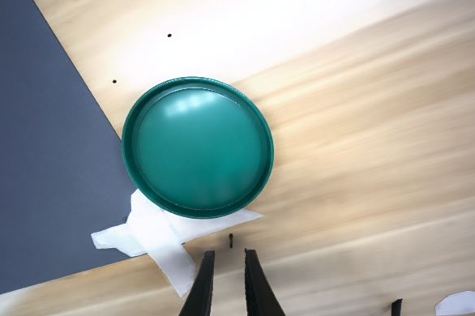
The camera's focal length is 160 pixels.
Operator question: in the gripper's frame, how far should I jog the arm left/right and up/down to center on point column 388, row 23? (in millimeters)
right: 77, then up: 138

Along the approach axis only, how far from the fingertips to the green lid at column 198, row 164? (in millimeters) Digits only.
11

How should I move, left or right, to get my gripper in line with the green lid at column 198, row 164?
left

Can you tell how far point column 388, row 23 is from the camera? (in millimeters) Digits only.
78

